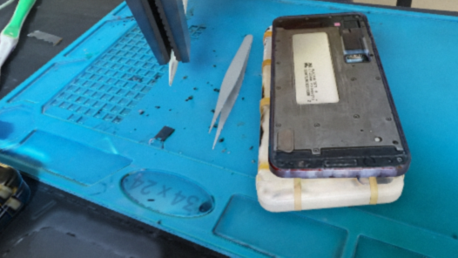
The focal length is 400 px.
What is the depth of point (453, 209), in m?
0.191
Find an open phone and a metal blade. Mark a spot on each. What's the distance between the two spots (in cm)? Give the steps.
Open phone: pixel (324, 137), depth ≈ 20.9 cm
Metal blade: pixel (44, 36), depth ≈ 36.3 cm
Difference across the image ≈ 24.1 cm
Depth difference = 36.3 - 20.9 = 15.4 cm
Distance = √(difference across the image² + depth difference²) = √(24.1² + 15.4²) = 28.6 cm
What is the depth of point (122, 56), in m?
0.322
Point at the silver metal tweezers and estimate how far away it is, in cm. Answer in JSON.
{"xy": [239, 66], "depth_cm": 27.8}
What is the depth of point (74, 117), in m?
0.275
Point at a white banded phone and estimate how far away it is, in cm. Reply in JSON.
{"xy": [306, 198], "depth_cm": 19.1}
